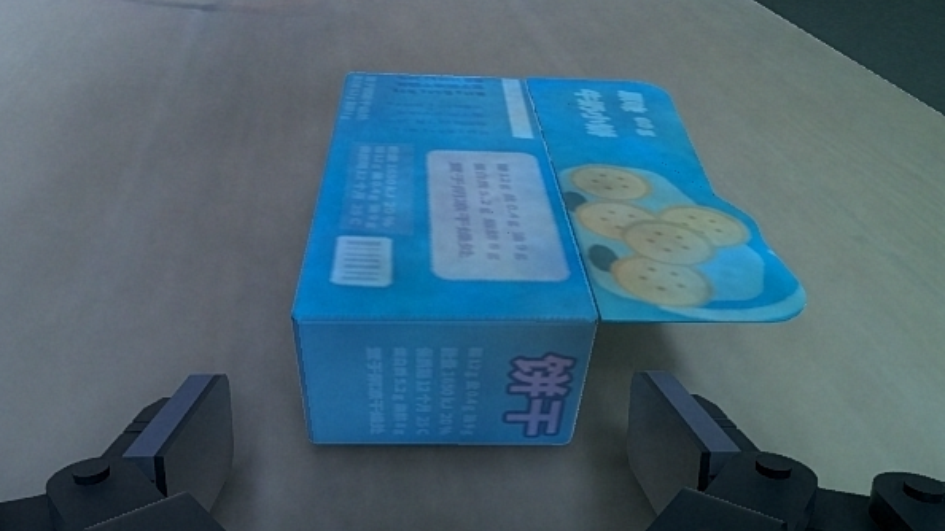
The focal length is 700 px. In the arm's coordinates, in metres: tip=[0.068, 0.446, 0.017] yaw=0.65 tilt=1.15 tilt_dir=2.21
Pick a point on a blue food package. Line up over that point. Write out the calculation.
Blue food package: pixel (419, 191)
Where the gripper would land: (430, 429)
Offset right in the image ~ -0.003 m
Offset up in the image ~ 0.041 m
Image right, in the arm's axes = (cos(yaw), sin(yaw)) = (cos(0.65), sin(0.65)) = (0.796, 0.605)
Image up, in the arm's axes = (-sin(yaw), cos(yaw)) = (-0.605, 0.796)
Move = offset right * image right + offset up * image up = -0.003 * (0.796, 0.605) + 0.041 * (-0.605, 0.796) = (-0.027, 0.031) m
Goal = tip + move = (0.068, 0.446) + (-0.027, 0.031) = (0.041, 0.477) m
Length of the move = sqrt((-0.027)**2 + 0.031**2) = 0.041 m
Lined up already (within 0.02 m)? 0.041 >= 0.02, so no
